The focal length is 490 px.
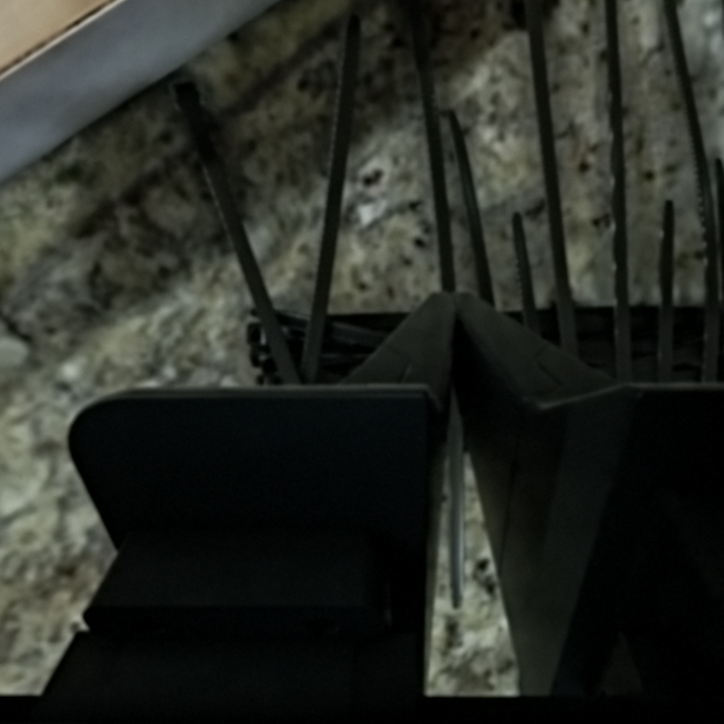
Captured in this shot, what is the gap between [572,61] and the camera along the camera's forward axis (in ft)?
0.499

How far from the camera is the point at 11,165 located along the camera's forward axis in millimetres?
139

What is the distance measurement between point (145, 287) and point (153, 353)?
0.065 feet

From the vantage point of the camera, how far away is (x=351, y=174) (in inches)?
5.94

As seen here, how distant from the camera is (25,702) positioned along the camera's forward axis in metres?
0.046

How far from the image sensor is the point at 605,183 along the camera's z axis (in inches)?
6.17

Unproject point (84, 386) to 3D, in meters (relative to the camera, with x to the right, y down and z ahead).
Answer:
(-0.080, 0.007, 0.152)

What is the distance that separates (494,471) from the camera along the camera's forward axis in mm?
75

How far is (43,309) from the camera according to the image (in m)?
0.149

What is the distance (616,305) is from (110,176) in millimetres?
156

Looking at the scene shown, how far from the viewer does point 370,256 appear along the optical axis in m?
0.154

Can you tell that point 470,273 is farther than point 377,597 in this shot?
Yes

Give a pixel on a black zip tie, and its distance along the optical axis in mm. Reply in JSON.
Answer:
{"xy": [264, 304], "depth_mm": 135}

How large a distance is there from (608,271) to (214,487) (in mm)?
157

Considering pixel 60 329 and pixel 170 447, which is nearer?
pixel 170 447

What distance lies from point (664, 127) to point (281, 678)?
0.629 ft

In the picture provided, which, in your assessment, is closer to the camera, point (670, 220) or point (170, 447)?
point (170, 447)

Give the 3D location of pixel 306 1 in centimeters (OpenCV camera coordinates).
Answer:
(-1.6, -10.9, 14.5)
